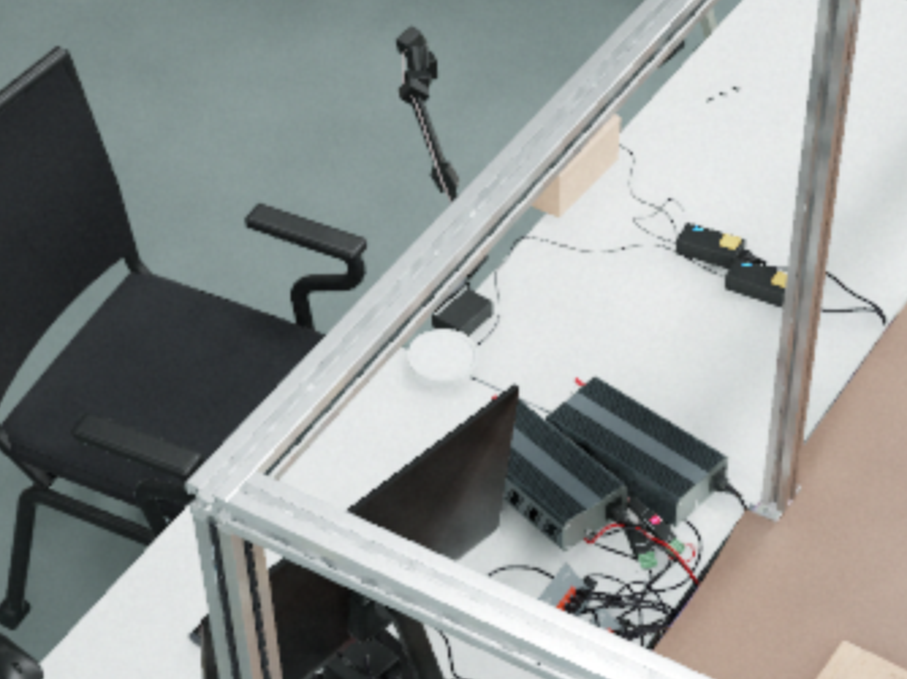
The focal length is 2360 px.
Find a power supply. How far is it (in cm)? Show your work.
Position in the image: (666, 468)
Opposite edges: (565, 401), (708, 497)
Apparent size = sqrt((708 - 565)^2 + (497 - 401)^2) = 172 px
Physical size ≈ 25.7 cm
Depth = focal length * physical size / apparent size = 2360 * 25.7 / 172 = 352.6 cm
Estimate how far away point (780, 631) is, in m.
3.267
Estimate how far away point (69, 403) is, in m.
3.884
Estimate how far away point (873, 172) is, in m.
3.894
